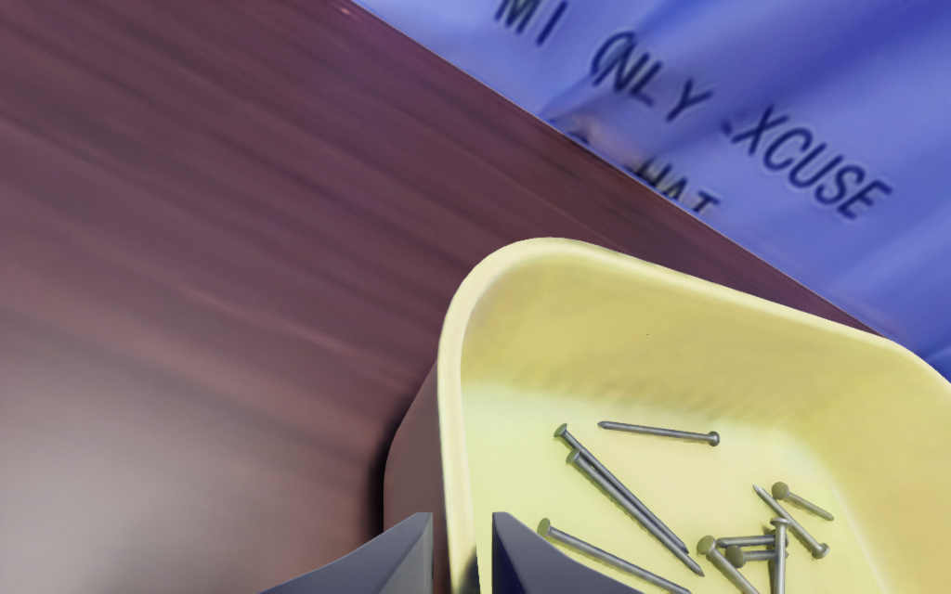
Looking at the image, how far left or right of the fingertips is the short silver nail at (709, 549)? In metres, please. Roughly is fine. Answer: right by 0.08
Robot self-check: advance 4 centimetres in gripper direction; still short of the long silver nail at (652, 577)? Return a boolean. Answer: true
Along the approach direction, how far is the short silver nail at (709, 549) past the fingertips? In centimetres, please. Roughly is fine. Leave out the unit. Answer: 9
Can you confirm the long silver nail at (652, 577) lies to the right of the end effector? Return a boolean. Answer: true
